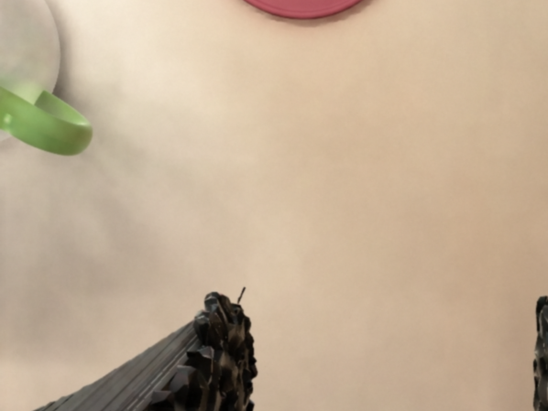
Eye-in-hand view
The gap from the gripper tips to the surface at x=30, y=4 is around 25.6 cm.
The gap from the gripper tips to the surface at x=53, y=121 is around 21.1 cm.
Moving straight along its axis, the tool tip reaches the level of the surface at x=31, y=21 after 21.6 cm.
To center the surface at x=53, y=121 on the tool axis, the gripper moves 10.9 cm to the left and 3.4 cm down.
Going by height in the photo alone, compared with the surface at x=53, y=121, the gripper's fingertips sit lower.
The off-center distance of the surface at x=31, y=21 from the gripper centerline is 12.6 cm to the left.
